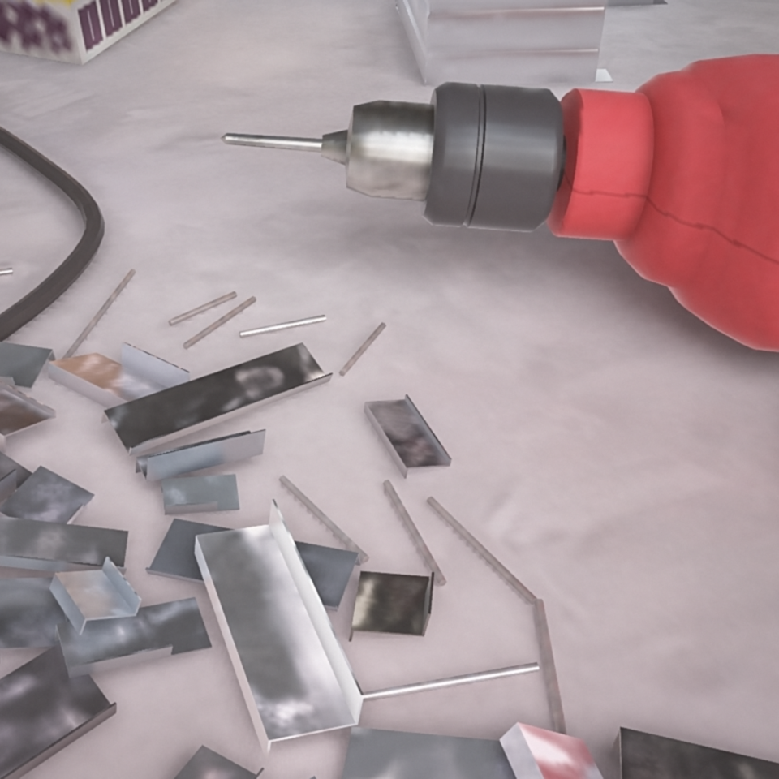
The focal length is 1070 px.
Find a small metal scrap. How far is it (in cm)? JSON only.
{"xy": [53, 540], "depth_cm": 22.8}
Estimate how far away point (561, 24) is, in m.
0.449
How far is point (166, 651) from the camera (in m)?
0.206
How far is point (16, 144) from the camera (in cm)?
40.3
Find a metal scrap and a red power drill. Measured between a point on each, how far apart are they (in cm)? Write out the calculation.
Metal scrap: at (264, 634), depth ≈ 20.5 cm
Red power drill: at (674, 143), depth ≈ 27.2 cm
Difference across the image ≈ 14.9 cm
Depth difference = 27.2 - 20.5 = 6.7 cm
Distance = √(difference across the image² + depth difference²) = √(14.9² + 6.7²) = 16.3 cm
